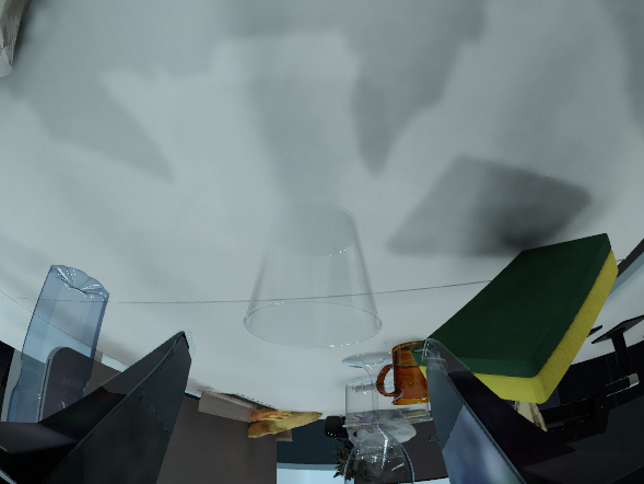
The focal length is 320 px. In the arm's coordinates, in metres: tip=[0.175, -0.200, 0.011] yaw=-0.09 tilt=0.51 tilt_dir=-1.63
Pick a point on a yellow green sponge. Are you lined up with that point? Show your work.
Yellow green sponge: at (525, 304)
Spot straight below the gripper: (302, 211)
Gap right in the image ≈ 0.098 m
Gap up in the image ≈ -0.010 m
Image right, in the arm's axes = (cos(yaw), sin(yaw)) = (cos(-0.09), sin(-0.09)) = (0.996, -0.090)
Image up, in the arm's axes = (-sin(yaw), cos(yaw)) = (0.090, 0.996)
Move = gap right · image right + gap up · image up = 0.098 · (0.996, -0.090) + (-0.010) · (0.090, 0.996) = (0.097, -0.019) m
New position = tip + move = (0.175, -0.200) + (0.097, -0.019) = (0.272, -0.219) m
Length of the move = √(0.097² + (-0.019)²) = 0.099 m
Lined up (within 0.02 m)? 0.099 ≥ 0.02, so no
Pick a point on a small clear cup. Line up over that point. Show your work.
Small clear cup: at (319, 238)
Spot straight below the gripper: (302, 211)
Gap right in the image ≈ 0.008 m
Gap up in the image ≈ 0.004 m
Image right, in the arm's axes = (cos(yaw), sin(yaw)) = (cos(-0.09), sin(-0.09)) = (0.996, -0.090)
Image up, in the arm's axes = (-sin(yaw), cos(yaw)) = (0.090, 0.996)
Move = gap right · image right + gap up · image up = 0.008 · (0.996, -0.090) + 0.004 · (0.090, 0.996) = (0.008, 0.003) m
New position = tip + move = (0.175, -0.200) + (0.008, 0.003) = (0.183, -0.197) m
Length of the move = √(0.008² + 0.003²) = 0.009 m
Lined up before the move (within 0.02 m)? 0.009 < 0.02, so yes
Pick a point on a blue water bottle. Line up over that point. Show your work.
Blue water bottle: at (69, 310)
Spot straight below the gripper: (302, 211)
Gap right in the image ≈ -0.182 m
Gap up in the image ≈ -0.069 m
Image right, in the arm's axes = (cos(yaw), sin(yaw)) = (cos(-0.09), sin(-0.09)) = (0.996, -0.090)
Image up, in the arm's axes = (-sin(yaw), cos(yaw)) = (0.090, 0.996)
Move = gap right · image right + gap up · image up = -0.182 · (0.996, -0.090) + (-0.069) · (0.090, 0.996) = (-0.187, -0.052) m
New position = tip + move = (0.175, -0.200) + (-0.187, -0.052) = (-0.012, -0.252) m
Length of the move = √((-0.187)² + (-0.052)²) = 0.194 m
Lined up before the move (within 0.02 m)? 0.194 ≥ 0.02, so no
